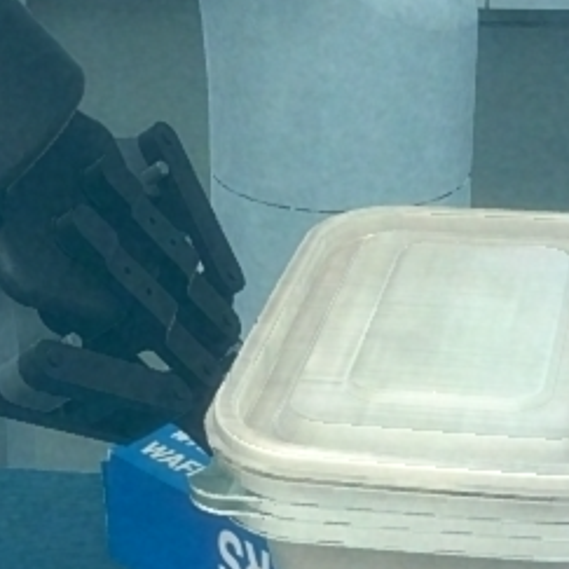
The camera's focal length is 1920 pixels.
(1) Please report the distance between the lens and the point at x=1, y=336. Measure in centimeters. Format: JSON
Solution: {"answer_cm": 51.8}
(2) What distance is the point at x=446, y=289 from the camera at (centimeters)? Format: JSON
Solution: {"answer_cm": 56.9}
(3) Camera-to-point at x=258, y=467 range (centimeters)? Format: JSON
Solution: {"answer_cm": 48.6}
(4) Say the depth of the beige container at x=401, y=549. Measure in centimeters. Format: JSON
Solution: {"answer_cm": 48.6}
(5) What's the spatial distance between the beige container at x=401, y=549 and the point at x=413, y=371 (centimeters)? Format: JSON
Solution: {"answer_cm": 5.6}
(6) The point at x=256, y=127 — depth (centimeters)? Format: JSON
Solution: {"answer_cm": 75.8}
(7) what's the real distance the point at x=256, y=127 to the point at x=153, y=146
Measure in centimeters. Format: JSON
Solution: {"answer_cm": 16.9}
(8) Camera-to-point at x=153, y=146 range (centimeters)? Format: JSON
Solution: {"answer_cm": 59.3}
